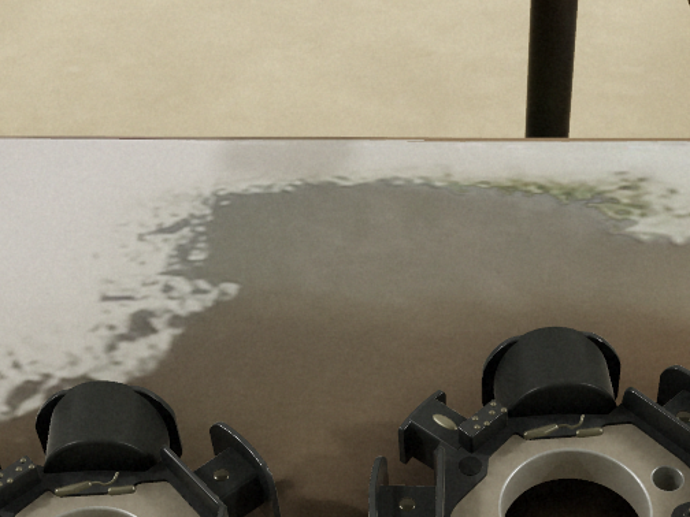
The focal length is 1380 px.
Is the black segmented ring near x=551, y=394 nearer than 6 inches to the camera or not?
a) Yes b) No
b
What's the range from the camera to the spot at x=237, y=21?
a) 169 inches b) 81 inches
b
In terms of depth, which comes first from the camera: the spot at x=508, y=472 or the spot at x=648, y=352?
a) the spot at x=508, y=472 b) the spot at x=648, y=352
a
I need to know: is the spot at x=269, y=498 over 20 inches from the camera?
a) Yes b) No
b
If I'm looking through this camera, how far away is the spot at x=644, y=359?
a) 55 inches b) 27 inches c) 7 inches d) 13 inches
d
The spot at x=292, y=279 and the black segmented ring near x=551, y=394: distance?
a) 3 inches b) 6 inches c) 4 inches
c
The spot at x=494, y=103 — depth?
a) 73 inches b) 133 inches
a
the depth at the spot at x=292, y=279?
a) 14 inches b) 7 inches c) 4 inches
a
